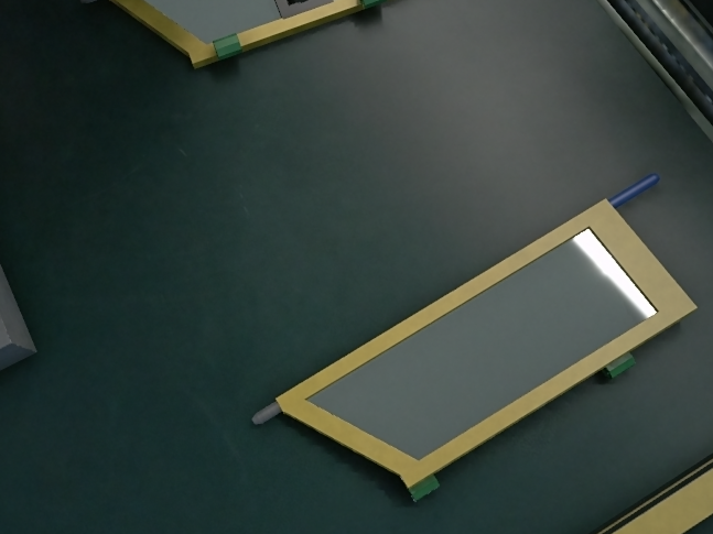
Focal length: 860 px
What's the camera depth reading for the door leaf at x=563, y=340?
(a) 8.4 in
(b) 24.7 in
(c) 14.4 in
(c)
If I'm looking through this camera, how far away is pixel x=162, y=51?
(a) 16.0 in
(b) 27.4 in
(a)
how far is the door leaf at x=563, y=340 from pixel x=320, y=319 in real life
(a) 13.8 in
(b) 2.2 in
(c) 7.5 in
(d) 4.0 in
(d)
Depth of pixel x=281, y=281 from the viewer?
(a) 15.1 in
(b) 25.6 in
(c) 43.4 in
(a)
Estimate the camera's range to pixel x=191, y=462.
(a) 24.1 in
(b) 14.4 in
(b)
